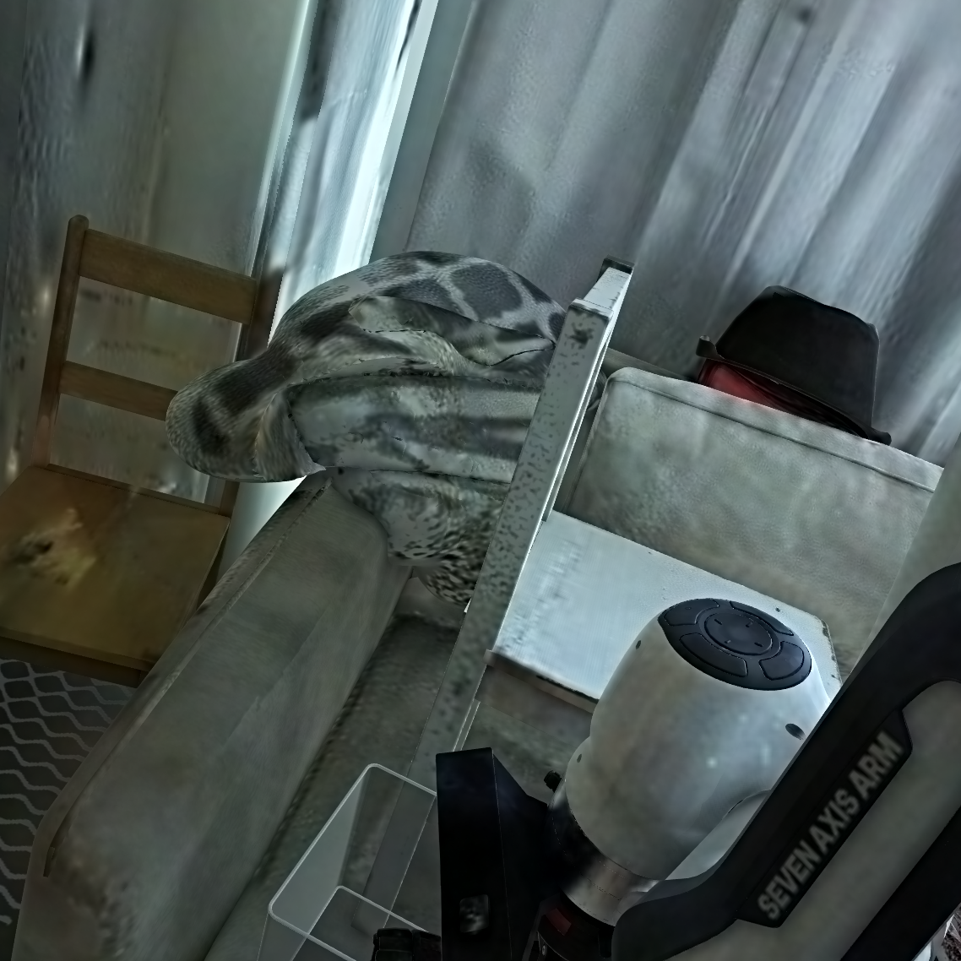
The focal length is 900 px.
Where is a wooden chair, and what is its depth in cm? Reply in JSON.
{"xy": [67, 604], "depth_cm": 101.0}
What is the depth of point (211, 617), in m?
0.694
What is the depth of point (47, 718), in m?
1.268
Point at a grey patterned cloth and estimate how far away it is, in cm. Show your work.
Location: (421, 426)
Endpoints: (407, 471), (415, 375)
Size in pixels = √((415 - 407)² + (471 - 375)²) = 96 px
Actual size ≈ 9.8 cm
Distance from the camera = focal length · actual size / size in pixels = 900 · 9.8 / 96 = 91.9 cm
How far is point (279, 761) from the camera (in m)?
0.729
